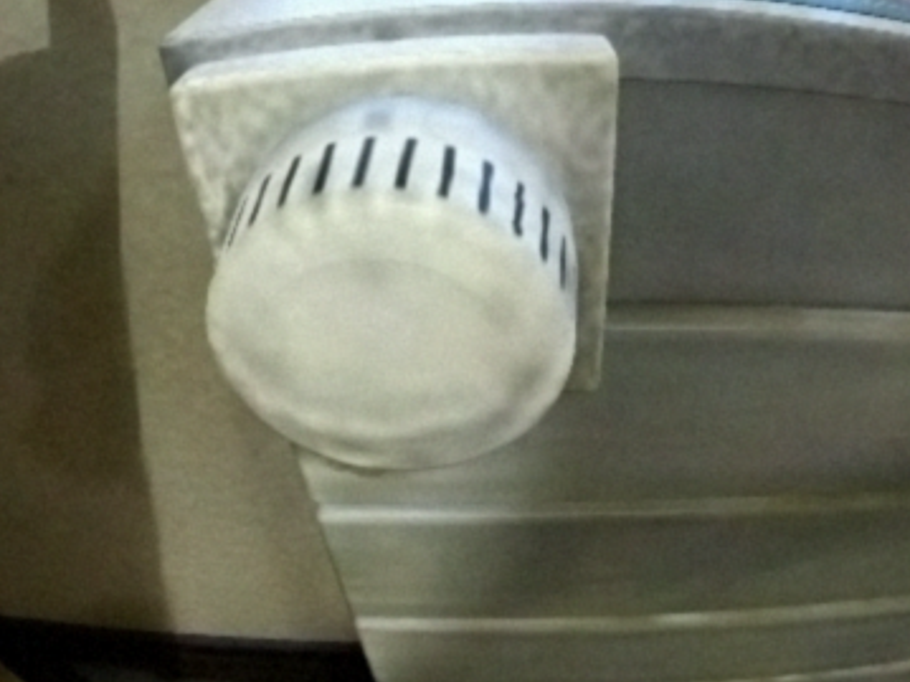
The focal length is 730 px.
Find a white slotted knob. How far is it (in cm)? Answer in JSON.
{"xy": [444, 267], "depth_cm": 10.0}
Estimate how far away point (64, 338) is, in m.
0.33
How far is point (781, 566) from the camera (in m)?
0.24
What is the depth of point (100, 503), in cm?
43.2
